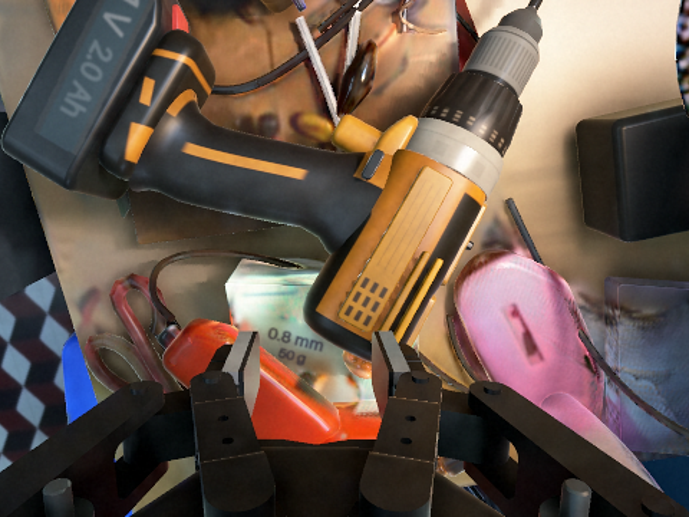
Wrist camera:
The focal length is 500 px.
Checking: how far is the dark brown cable at (214, 252) from the black cable at (244, 89) (mm)? Leave out the unit.
97
Checking: how far is the spot at pixel (645, 122) from the spot at pixel (419, 71) (mm)? Leave out the unit.
121
Checking: how far is the spot at pixel (316, 84) from the spot at pixel (114, 125) (mm)? Leave out the unit.
117
Checking: how far is the spot at pixel (586, 141) from the spot at pixel (272, 144) (mm)? Leave out the unit.
192
